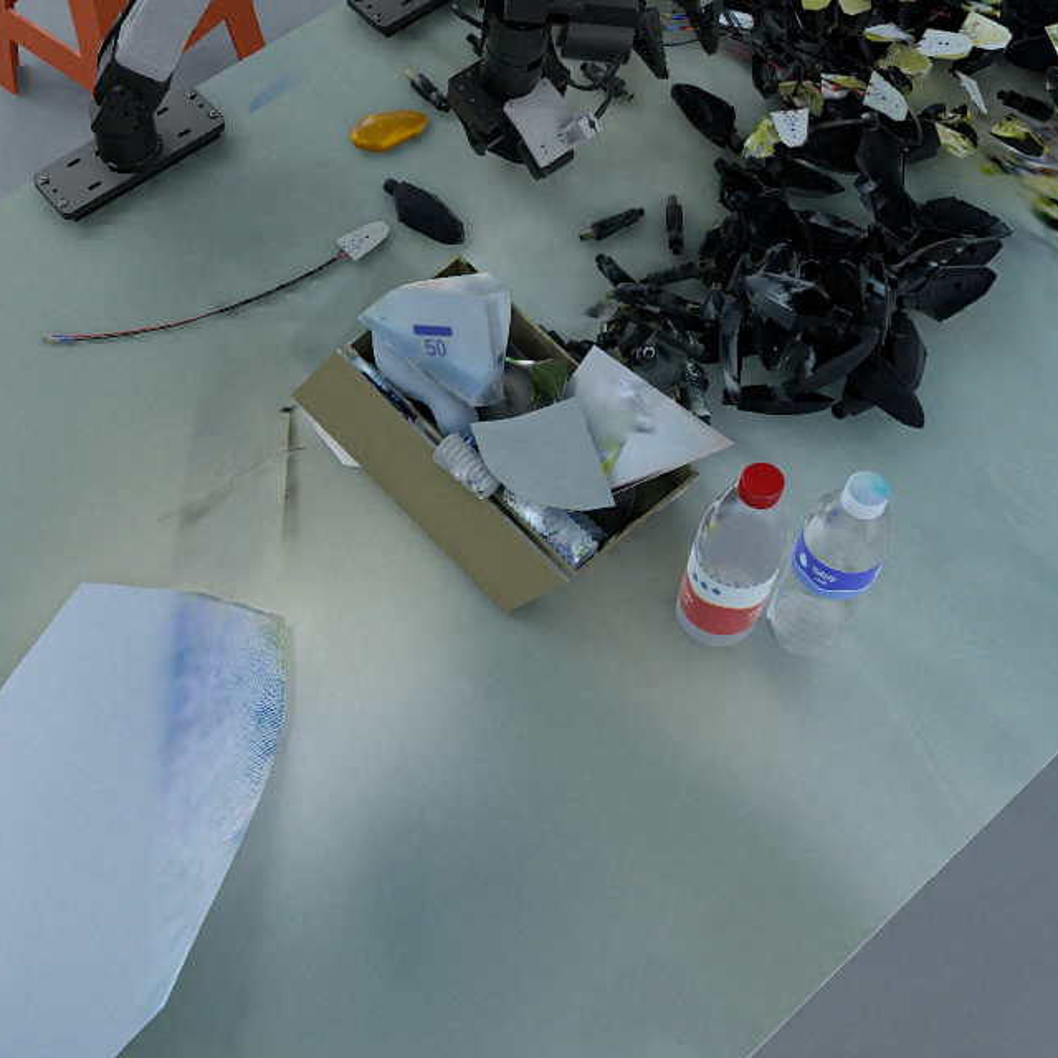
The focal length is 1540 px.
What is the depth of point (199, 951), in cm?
119.1
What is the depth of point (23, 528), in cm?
139.1
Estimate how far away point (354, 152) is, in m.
1.58
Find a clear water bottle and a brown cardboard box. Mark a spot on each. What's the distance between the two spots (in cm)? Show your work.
Clear water bottle: at (804, 592), depth ≈ 118.7 cm
Brown cardboard box: at (352, 399), depth ≈ 136.5 cm
Difference in the image plane ≈ 37.8 cm
Depth difference = 136.5 - 118.7 = 17.8 cm
Total distance = √(difference in the image plane² + depth difference²) = √(37.8² + 17.8²) = 41.8 cm
